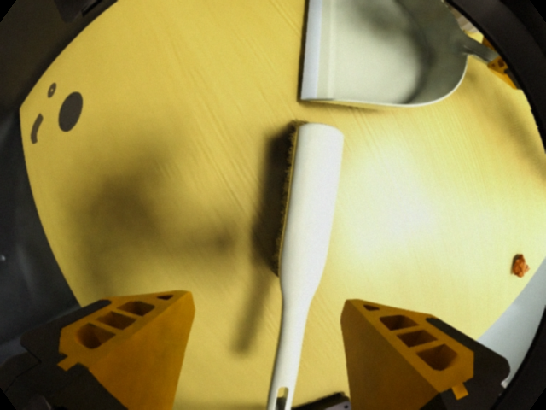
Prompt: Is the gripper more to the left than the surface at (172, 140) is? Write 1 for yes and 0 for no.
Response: 0

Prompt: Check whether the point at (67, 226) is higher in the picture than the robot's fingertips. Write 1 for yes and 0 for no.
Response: 1.

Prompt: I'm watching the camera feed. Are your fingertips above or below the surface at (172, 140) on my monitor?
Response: The fingertips appear below the surface at (172, 140) in the picture.

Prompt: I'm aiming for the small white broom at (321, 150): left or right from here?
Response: Right, no doubt.

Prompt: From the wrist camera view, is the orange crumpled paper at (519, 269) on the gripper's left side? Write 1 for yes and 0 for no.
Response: 0

